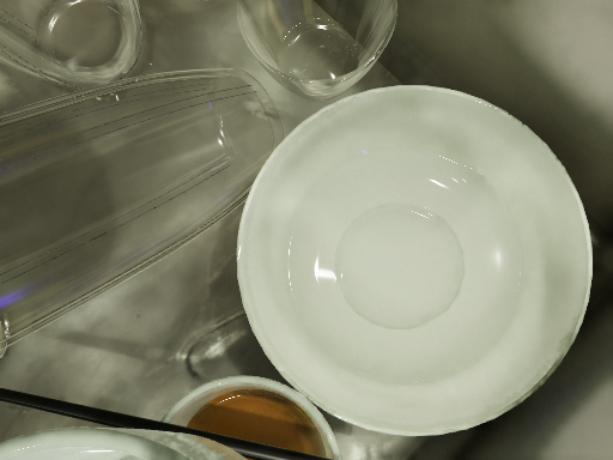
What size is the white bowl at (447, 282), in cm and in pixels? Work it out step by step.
True size ≈ 16.8 cm
Opposite edges: (237, 260), (592, 260)
Apparent size = 592 - 237 = 355 px
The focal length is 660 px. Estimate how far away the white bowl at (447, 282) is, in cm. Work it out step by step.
Distance = focal length × true size / apparent size = 660 × 16.8 / 355 = 31.2 cm
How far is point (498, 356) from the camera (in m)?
0.335
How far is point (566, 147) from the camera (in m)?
0.332
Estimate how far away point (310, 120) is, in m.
0.316
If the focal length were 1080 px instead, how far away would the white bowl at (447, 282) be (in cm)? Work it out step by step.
Distance = focal length × true size / apparent size = 1080 × 16.8 / 355 = 51.1 cm
